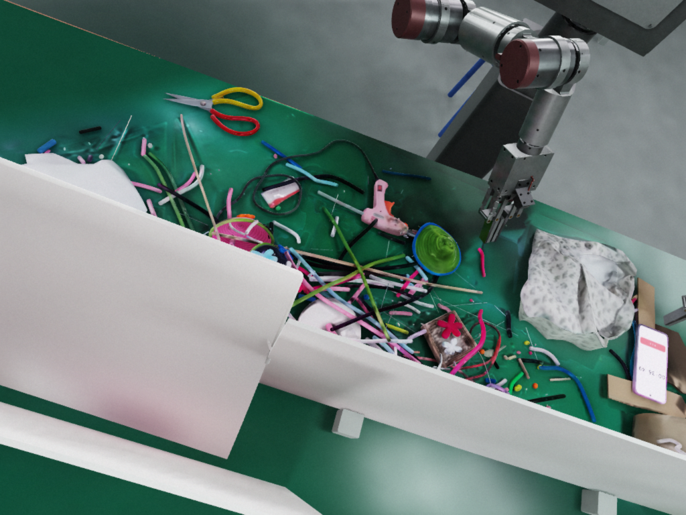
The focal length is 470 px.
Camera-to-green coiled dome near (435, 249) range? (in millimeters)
963 mm
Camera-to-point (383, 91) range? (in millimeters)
2102 mm
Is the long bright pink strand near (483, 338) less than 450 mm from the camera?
No
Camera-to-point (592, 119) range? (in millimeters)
2360 mm
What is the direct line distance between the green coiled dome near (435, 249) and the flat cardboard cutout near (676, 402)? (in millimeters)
616 mm
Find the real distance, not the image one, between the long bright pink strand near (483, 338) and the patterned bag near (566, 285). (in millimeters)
240 mm
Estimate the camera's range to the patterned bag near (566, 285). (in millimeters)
982 mm
